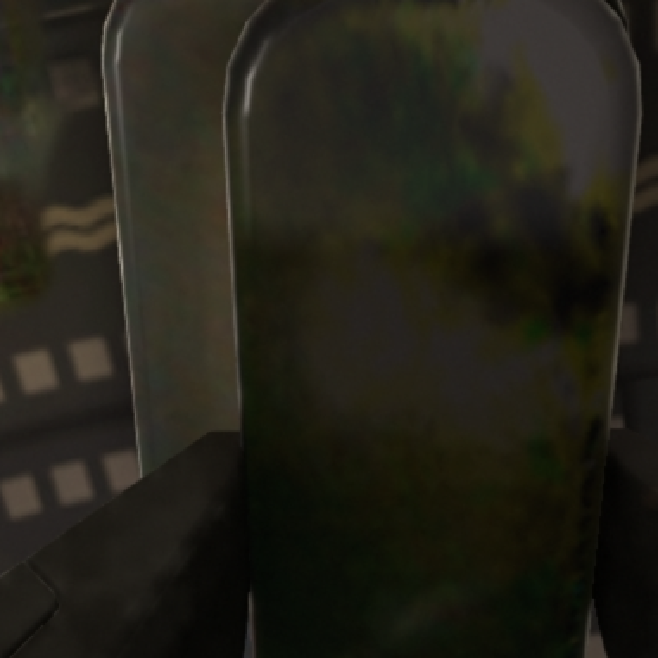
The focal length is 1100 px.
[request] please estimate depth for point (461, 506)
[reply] roughly 9.7 cm
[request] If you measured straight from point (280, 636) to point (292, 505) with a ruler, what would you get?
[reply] roughly 1.5 cm
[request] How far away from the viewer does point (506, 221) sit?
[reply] roughly 8.7 cm
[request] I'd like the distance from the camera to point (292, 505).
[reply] roughly 9.8 cm
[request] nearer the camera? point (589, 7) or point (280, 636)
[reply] point (589, 7)
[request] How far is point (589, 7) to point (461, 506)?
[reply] roughly 4.3 cm
